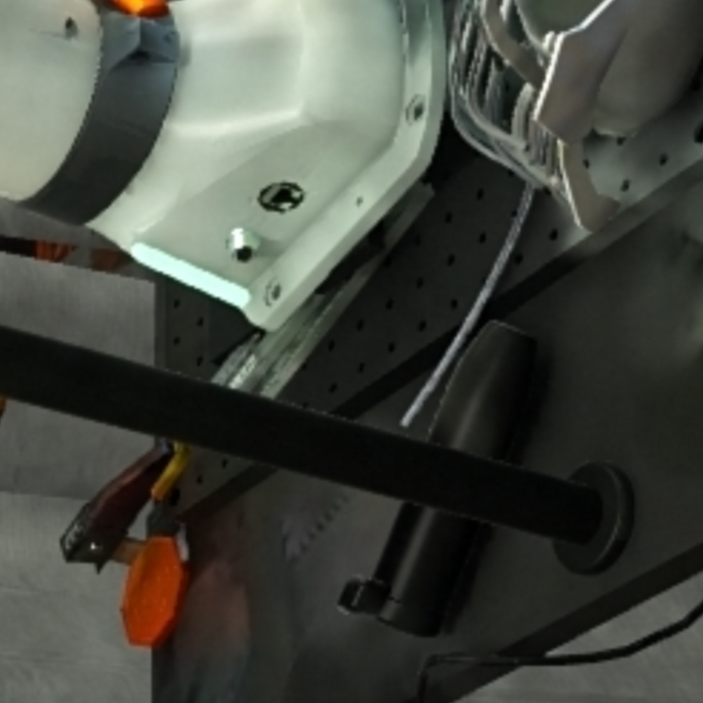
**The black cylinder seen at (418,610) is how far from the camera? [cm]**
I'd say 112.8 cm.

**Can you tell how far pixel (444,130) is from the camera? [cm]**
Depth: 124.2 cm.

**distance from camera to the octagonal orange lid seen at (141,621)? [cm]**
Around 139.0 cm.

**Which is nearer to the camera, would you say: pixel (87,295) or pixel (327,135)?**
It looks like pixel (327,135) is nearer.

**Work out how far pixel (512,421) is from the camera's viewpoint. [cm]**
About 112.5 cm.

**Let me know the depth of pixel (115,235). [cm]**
I'd say 124.8 cm.

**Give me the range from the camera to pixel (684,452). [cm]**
That's 104.0 cm.

